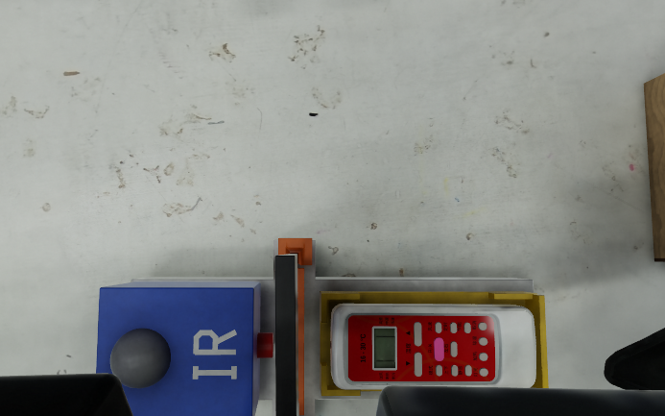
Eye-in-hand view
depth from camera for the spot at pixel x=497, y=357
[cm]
25.0
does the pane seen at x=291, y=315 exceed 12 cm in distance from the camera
No.
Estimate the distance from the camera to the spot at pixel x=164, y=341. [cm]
20.3
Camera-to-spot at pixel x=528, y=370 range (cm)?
25.1
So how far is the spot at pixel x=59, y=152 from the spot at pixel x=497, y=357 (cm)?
35.7
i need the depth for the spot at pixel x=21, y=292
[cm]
26.9
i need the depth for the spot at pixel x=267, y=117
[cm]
31.0
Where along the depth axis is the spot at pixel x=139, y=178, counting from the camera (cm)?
29.1
